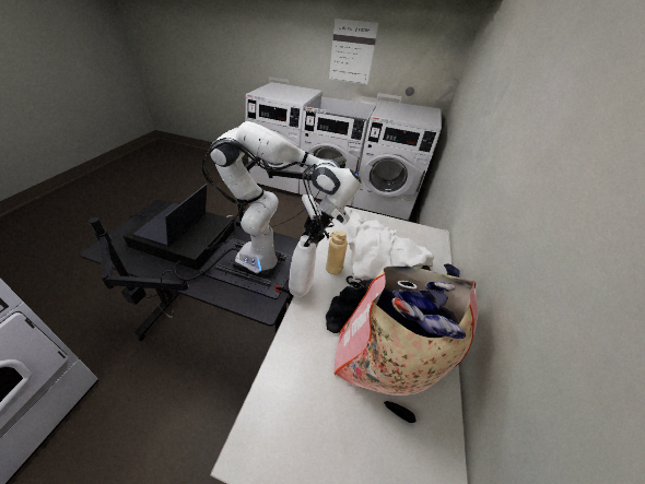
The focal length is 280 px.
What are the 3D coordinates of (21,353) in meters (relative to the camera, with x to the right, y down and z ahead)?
(-1.417, 0.514, 1.296)

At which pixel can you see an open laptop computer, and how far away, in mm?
[177,222], 1452 mm

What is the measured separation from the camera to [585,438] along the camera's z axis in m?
0.584

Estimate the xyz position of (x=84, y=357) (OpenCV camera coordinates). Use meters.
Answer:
(-1.666, 0.795, 1.948)

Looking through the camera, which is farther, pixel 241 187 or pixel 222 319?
pixel 222 319

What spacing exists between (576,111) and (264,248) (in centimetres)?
124.5

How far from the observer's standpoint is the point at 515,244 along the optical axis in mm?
1007

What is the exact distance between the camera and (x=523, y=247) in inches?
37.57

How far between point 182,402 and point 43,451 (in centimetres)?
71.7

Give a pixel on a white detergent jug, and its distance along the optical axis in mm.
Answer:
(304, 256), 1189 mm

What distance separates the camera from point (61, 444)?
161.1 centimetres

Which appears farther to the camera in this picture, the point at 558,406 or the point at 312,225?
the point at 312,225

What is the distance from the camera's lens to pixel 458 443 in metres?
1.014

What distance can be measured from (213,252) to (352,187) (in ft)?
3.230

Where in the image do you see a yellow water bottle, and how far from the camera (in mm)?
(333, 264), 1444 mm

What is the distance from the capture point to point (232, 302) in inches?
54.81

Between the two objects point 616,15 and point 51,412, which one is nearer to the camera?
point 616,15

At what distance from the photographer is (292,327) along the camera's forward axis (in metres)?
1.257

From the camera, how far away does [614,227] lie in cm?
61.9

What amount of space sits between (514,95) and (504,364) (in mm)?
1209
